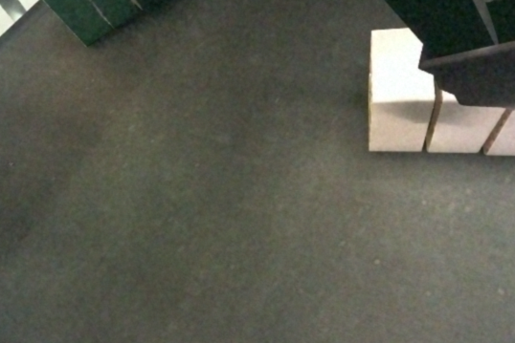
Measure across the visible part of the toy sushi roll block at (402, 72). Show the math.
Real span ≈ 4.9 cm
Endpoints: (402, 28), (402, 151)
Span in the image = 151 − 28 = 123 px
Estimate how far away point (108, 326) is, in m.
0.130
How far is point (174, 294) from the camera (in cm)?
13.2
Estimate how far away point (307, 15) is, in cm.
20.1
